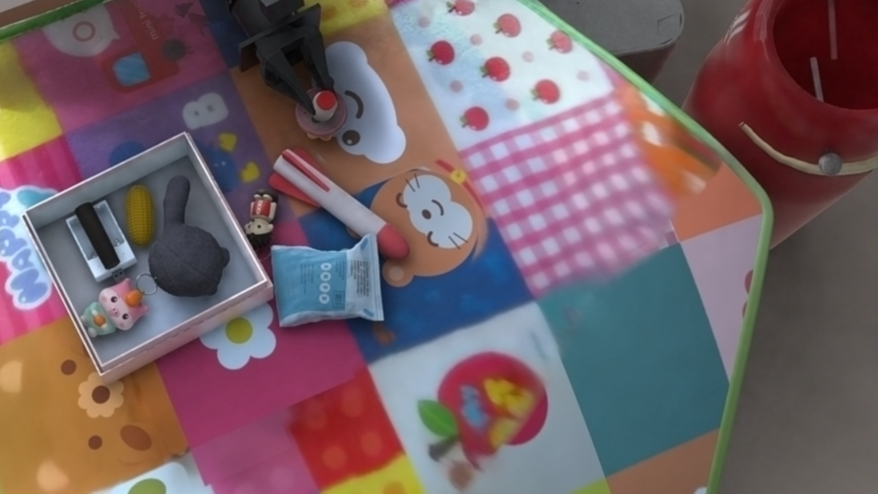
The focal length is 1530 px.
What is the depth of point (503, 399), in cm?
162.7
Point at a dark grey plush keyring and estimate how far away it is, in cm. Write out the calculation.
Position in the image: (200, 270)
Edges: (160, 234), (230, 257)
Size in pixels = sqrt((230 - 160)^2 + (257 - 234)^2) = 74 px
Physical size ≈ 8.0 cm
Distance from the camera = focal length * physical size / size in pixels = 1530 * 8.0 / 74 = 165.4 cm
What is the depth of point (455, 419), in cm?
161.1
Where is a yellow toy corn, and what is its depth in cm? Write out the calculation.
Position in the image: (137, 217)
Edges: (139, 185), (139, 247)
Size in pixels = 247 - 185 = 62 px
Physical size ≈ 6.7 cm
Distance from the camera = focal length * physical size / size in pixels = 1530 * 6.7 / 62 = 165.3 cm
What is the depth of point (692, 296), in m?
1.732
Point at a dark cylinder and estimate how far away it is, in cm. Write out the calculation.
Position in the image: (113, 260)
Edges: (81, 204), (113, 267)
Size in pixels = sqrt((113 - 81)^2 + (267 - 204)^2) = 71 px
Physical size ≈ 7.7 cm
Distance from the camera = focal length * physical size / size in pixels = 1530 * 7.7 / 71 = 165.9 cm
